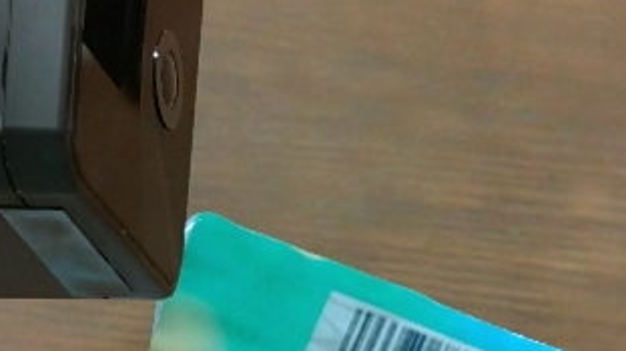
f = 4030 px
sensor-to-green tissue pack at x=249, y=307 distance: 59 cm
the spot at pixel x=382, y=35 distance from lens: 67 cm
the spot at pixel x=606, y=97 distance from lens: 66 cm
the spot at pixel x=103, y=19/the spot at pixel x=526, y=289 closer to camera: The spot at pixel x=103, y=19
